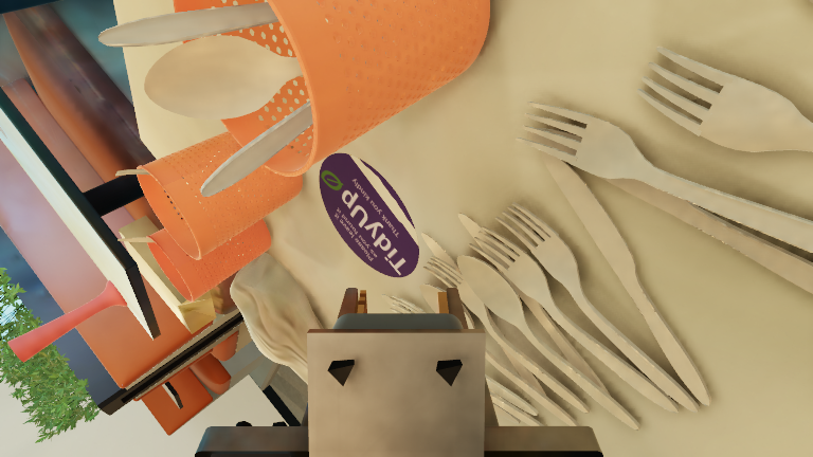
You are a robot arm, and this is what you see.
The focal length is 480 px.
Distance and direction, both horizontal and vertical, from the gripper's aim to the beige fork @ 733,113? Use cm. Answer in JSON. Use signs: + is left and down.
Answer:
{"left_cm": -11.4, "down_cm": -6.0}
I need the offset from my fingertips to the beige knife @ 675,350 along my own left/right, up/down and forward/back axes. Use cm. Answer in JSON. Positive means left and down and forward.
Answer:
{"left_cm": -13.9, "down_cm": 6.8, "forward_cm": 5.1}
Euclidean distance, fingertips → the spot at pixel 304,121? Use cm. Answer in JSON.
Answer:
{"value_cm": 9.7}
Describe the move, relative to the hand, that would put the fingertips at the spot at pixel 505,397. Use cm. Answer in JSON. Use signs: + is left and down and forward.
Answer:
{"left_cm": -8.0, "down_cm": 19.5, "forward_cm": 13.5}
